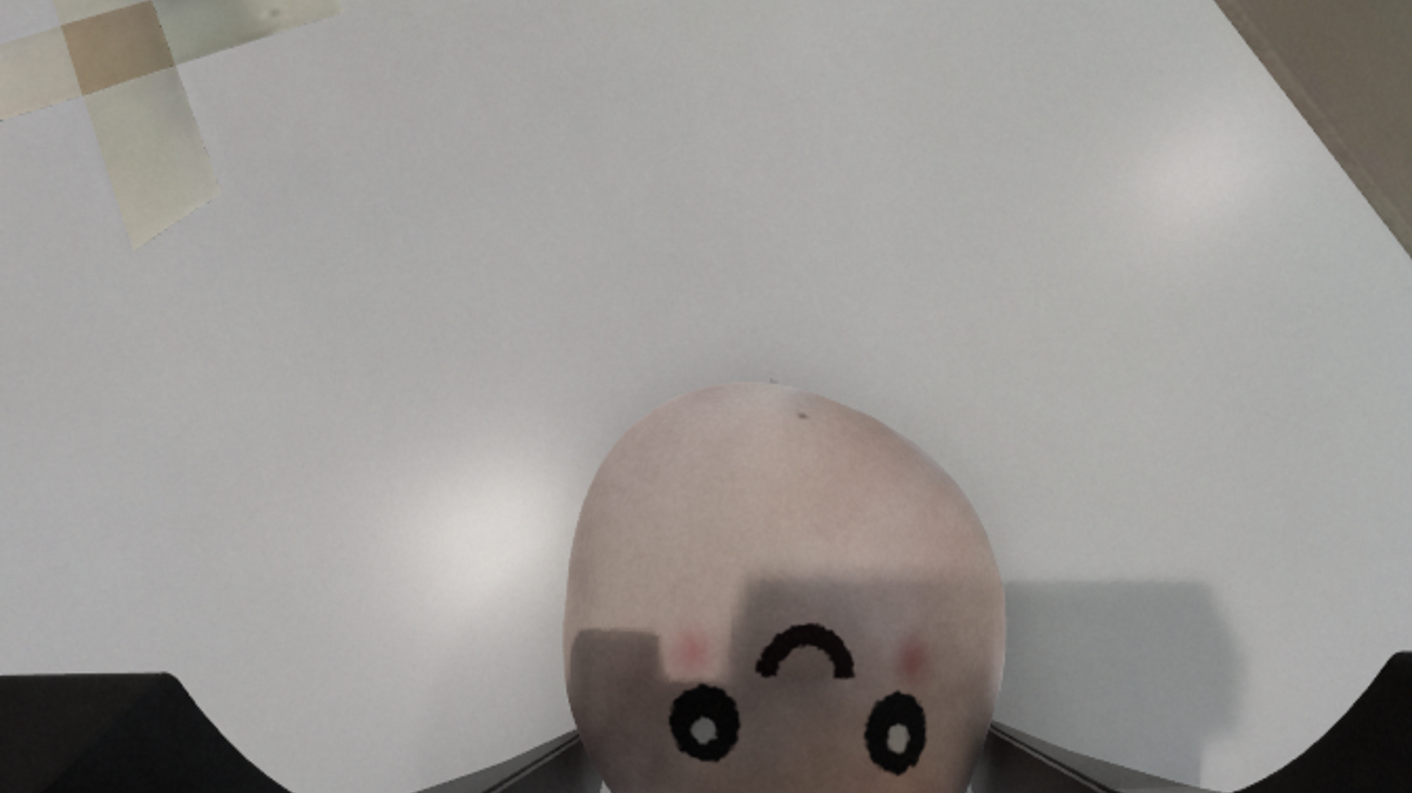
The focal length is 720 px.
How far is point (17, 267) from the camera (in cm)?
19.0
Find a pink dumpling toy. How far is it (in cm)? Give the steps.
Position in the image: (773, 538)
Opposite edges: (587, 493), (971, 780)
Apparent size = √((971 − 587)² + (780 − 493)²) = 479 px
Actual size ≈ 8.3 cm
Depth = focal length × actual size ÷ apparent size = 720 × 8.3 ÷ 479 = 12.5 cm
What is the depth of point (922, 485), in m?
0.14
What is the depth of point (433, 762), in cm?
16.6
